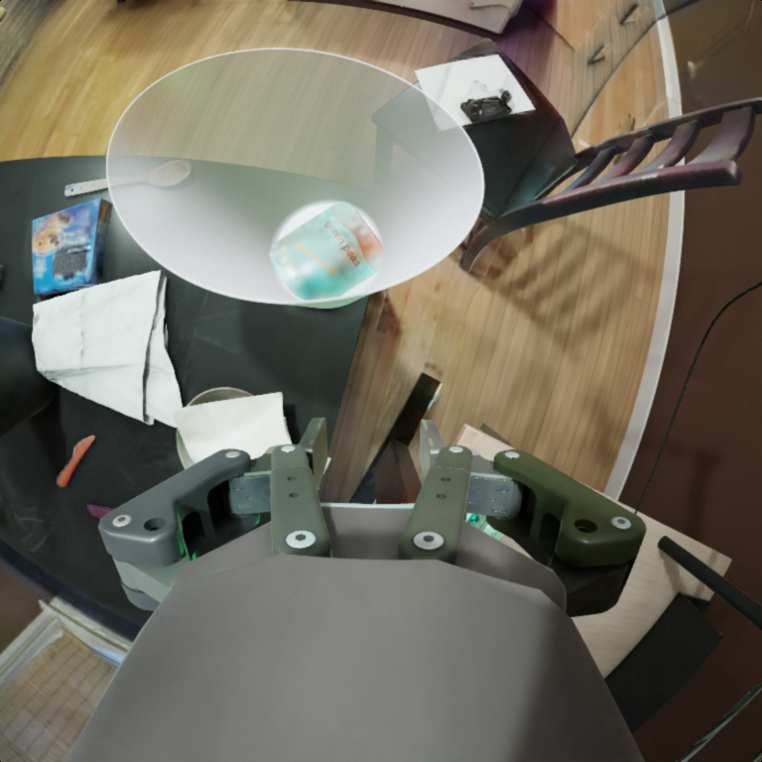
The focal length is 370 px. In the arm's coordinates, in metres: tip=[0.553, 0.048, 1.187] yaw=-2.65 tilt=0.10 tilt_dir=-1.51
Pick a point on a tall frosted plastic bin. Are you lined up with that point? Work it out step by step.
Tall frosted plastic bin: pixel (239, 194)
Where the gripper would land: (366, 347)
Offset right in the picture ≈ -0.146 m
Offset up in the picture ≈ 0.208 m
Picture right, in the arm's axes = (cos(yaw), sin(yaw)) = (cos(-2.65), sin(-2.65)) = (-0.882, -0.472)
Picture up, in the arm's axes = (-sin(yaw), cos(yaw)) = (0.472, -0.882)
Move = offset right · picture right + offset up · picture up = -0.146 · (-0.882, -0.472) + 0.208 · (0.472, -0.882) = (0.227, -0.115) m
New position = tip + move = (0.553, 0.048) + (0.227, -0.115) = (0.780, -0.067) m
Length of the move = √(0.227² + (-0.115)²) = 0.254 m
Lined up (within 0.02 m)? 0.254 ≥ 0.02, so no
